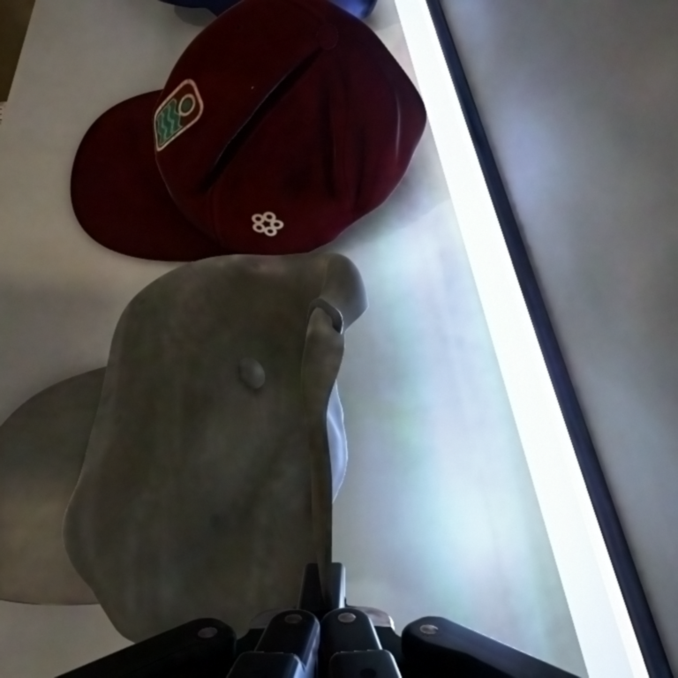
[request] How far back from the lens is the red cap at (240,172)? [centimeters]
[reply] The distance from the camera to the red cap at (240,172) is 36 cm.
[request] Camera-to-surface at (39,54) range? [centimeters]
[reply] Along the camera's viewing axis, the surface at (39,54) is 47 cm out.
[request] Guess how far the surface at (185,408) is from the lens. [centimeters]
[reply] From the look of it, the surface at (185,408) is 19 cm from the camera.
[request] From where this photo was taken, how far away is the surface at (259,103)? [centimeters]
[reply] Relative to the camera, the surface at (259,103) sits at a depth of 35 cm.
